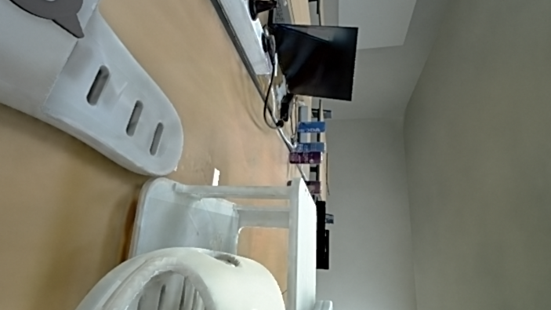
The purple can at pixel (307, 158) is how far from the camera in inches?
42.6 in
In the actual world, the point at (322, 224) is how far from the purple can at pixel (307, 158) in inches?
41.3 in
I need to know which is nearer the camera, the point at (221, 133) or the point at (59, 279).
The point at (59, 279)
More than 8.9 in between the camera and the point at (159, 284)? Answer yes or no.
No
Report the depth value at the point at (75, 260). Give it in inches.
8.0 in
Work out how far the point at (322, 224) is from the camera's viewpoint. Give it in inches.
77.9 in
